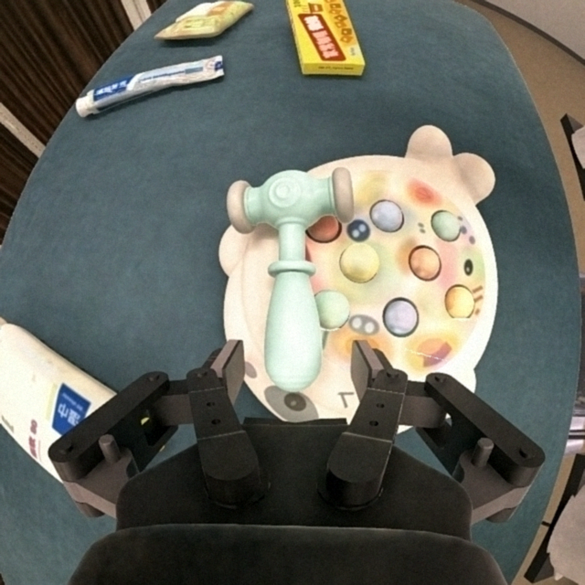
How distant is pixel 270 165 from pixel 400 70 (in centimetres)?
23.6

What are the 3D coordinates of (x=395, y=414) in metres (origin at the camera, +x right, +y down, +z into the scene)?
(0.028, 0.033, 0.073)

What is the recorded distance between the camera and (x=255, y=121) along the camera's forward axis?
0.266 metres

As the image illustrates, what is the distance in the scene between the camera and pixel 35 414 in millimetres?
156

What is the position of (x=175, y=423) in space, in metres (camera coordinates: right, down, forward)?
(-0.046, 0.051, 0.102)

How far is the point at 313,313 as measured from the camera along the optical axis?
15.0 centimetres

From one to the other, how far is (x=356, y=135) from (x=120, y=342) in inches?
11.49

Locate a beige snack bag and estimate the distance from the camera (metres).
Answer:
(202, 20), 0.275 metres

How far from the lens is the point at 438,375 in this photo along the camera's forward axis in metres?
0.099

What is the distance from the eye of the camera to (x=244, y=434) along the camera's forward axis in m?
0.063

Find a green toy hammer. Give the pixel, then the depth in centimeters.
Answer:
(294,196), 15.1 centimeters

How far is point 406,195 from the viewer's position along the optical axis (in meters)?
0.191

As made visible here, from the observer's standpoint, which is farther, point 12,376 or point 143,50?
point 143,50

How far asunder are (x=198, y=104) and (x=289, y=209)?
9.10 inches

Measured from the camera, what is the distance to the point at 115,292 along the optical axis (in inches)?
9.04

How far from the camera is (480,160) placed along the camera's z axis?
0.619 feet

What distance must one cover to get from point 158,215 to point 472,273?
0.858ft

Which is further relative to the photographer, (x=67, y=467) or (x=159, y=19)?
(x=159, y=19)
